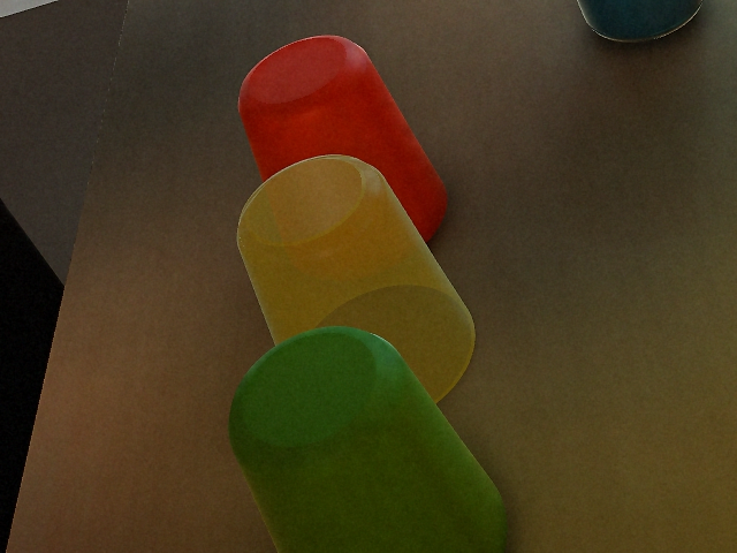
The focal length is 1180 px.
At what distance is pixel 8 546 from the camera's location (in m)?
0.459

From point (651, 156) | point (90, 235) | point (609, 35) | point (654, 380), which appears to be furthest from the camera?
point (90, 235)

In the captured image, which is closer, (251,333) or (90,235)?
(251,333)

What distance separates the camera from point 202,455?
0.459 metres

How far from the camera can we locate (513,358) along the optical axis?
44.0cm

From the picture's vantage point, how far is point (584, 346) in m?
0.433

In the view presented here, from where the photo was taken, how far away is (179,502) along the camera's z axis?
1.462 ft

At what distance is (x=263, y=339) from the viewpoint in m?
0.495

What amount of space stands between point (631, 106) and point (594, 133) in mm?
22

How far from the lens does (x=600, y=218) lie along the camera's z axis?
0.478 metres

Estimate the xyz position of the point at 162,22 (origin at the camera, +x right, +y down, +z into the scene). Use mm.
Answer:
(-128, -158, 733)

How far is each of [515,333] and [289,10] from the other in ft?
1.035

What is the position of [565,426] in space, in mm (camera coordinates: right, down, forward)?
(69, 52, 410)

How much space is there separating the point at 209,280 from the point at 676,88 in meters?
0.226

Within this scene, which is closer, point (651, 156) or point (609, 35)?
point (651, 156)

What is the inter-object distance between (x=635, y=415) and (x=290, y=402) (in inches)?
5.10

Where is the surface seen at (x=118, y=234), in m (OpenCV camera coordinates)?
(-0.125, -0.021, 0.586)

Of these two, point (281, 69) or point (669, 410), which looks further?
point (281, 69)

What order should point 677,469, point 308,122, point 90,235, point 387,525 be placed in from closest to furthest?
1. point 387,525
2. point 677,469
3. point 308,122
4. point 90,235

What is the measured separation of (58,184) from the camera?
2095 mm

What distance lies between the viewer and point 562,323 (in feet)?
1.459

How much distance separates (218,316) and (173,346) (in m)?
0.023

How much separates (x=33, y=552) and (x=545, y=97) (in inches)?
11.78
